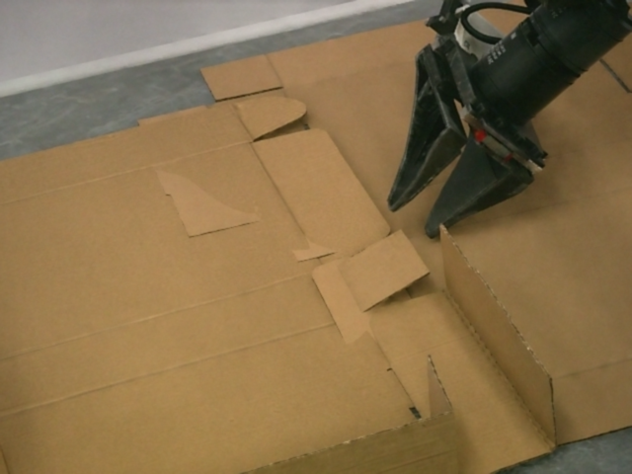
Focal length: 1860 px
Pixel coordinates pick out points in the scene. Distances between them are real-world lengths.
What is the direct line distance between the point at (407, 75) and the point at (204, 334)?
0.36 m.
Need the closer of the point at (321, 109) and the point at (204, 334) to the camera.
The point at (204, 334).
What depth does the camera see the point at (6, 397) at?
1.24 m.
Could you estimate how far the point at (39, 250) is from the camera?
1.37 m.
